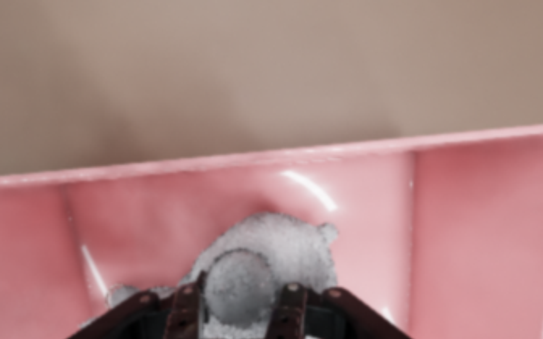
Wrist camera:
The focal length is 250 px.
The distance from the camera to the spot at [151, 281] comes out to 206 millimetres.
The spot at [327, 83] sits 209 millimetres from the camera.
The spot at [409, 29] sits 210 millimetres from the camera.
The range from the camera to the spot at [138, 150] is 205 millimetres.
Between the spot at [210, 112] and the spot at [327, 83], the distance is 96 millimetres.
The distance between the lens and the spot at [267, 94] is 207 millimetres.
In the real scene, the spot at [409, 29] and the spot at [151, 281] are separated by 298 millimetres, point to point.
